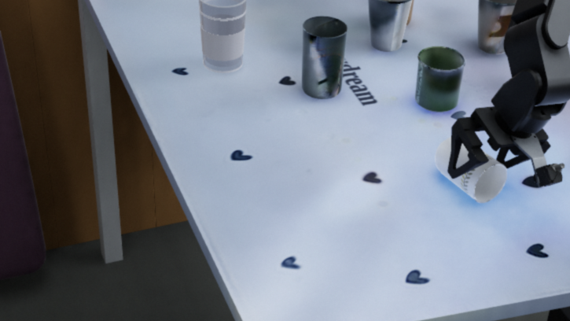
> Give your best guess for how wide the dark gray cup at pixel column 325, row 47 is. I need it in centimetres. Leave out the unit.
7
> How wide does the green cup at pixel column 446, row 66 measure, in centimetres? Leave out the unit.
7
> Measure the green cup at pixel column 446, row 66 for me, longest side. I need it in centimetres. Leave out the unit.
11
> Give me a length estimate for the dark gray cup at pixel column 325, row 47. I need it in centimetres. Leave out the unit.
13
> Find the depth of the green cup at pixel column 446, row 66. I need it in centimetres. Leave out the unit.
173
